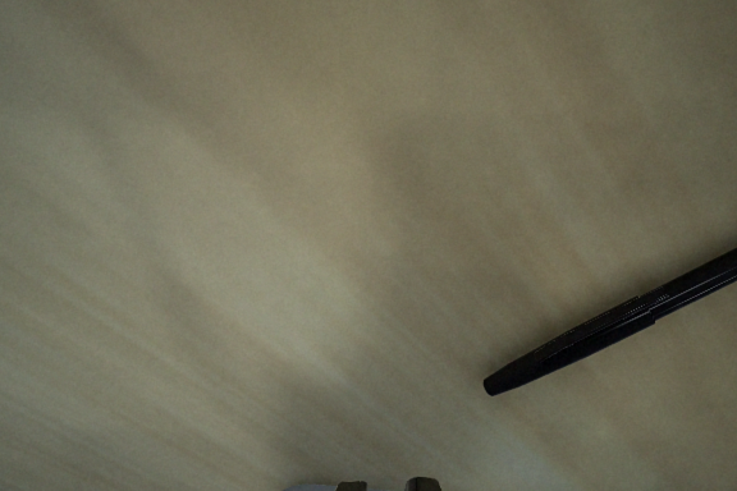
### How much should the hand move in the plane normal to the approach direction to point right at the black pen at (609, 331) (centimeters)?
Move the gripper 7.0 centimeters right and 2.8 centimeters down.

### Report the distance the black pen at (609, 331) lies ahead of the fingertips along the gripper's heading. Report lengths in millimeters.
Around 84 millimeters to go.

